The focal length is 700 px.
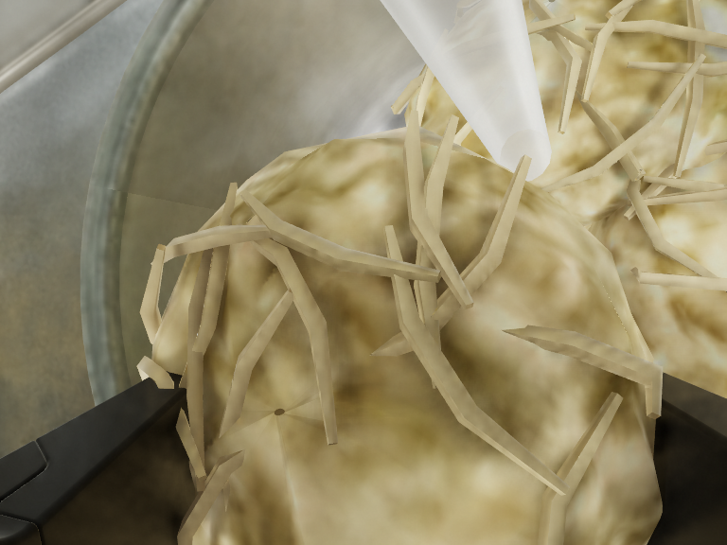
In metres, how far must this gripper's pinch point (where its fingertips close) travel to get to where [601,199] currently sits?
0.055

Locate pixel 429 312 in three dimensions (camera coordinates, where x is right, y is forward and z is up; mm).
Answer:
(7, 79, -5)

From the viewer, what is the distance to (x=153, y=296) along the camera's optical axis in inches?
4.02

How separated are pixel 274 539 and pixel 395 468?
0.066 feet

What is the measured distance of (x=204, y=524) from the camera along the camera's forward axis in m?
0.099

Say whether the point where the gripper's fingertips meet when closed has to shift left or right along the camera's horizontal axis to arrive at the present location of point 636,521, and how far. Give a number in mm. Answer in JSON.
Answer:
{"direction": "right", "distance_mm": 27}

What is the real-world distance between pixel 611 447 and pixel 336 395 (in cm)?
3.2

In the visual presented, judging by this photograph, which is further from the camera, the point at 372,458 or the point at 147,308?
the point at 147,308

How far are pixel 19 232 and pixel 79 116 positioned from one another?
56 mm

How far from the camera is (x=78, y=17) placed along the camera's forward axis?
28.6cm

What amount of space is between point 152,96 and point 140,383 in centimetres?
6.1

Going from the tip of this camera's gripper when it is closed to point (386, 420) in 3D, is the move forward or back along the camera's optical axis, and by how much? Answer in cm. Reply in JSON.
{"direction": "back", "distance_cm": 3.2}

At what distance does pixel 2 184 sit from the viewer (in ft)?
0.980

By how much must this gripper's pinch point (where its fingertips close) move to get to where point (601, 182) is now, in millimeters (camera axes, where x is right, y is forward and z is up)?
(39, 19, 35)

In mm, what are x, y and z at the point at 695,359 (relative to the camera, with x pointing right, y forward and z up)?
(57, 120, -15)

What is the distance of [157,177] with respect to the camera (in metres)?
0.143

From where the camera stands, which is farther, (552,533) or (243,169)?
(243,169)

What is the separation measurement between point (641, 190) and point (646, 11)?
35mm

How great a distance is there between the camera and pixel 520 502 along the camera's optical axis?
0.077 meters

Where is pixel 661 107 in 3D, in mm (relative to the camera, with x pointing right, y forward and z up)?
(52, 122, 29)

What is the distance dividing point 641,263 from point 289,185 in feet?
0.222

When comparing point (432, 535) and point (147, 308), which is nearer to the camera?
point (432, 535)

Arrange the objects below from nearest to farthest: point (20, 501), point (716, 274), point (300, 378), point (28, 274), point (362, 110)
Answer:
point (20, 501)
point (300, 378)
point (716, 274)
point (362, 110)
point (28, 274)

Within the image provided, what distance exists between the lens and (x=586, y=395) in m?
0.078

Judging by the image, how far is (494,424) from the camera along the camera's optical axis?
2.92 inches

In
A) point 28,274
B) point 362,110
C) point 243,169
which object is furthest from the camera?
point 28,274

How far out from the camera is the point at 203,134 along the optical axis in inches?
6.02
